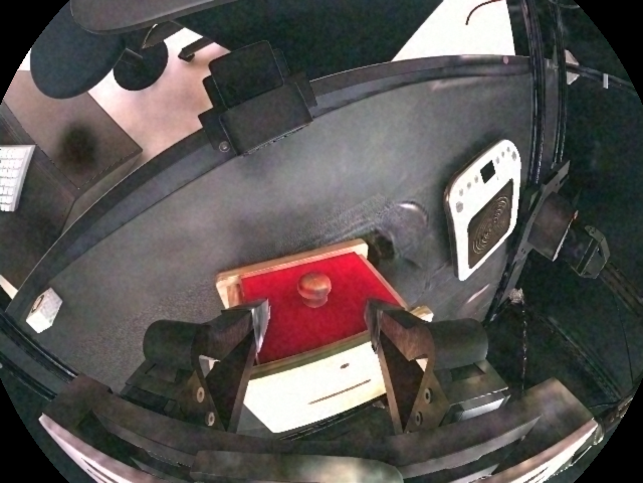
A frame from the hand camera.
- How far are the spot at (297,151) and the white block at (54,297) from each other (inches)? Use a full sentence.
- Going straight from the spot at (297,151) to the white block at (54,297) covers 11.2 inches.
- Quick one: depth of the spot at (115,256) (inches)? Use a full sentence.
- The estimated depth of the spot at (115,256) from the camera is 6.0 inches.
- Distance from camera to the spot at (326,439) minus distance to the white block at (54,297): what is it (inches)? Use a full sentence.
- The distance from the camera to the spot at (326,439) exceeds that to the white block at (54,297) by 16.6 inches.
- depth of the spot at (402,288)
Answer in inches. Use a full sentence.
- The picture puts the spot at (402,288) at a depth of 12.7 inches.
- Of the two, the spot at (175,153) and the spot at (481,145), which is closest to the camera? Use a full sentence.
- Out of the spot at (175,153) and the spot at (481,145), closest to the camera is the spot at (175,153).
